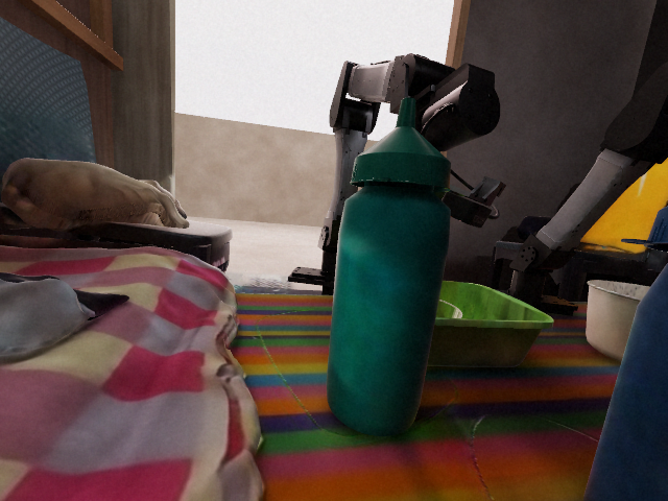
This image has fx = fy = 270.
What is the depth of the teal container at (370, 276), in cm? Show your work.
True span ≈ 20.8 cm
Edge pixels: (375, 436), (398, 186)
Apparent span = √((398 - 375)² + (436 - 186)²) = 251 px
Depth = focal length × true span / apparent span = 270 × 20.8 / 251 = 22.4 cm
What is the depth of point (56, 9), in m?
0.701
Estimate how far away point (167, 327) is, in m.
0.317
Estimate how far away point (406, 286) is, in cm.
20.6
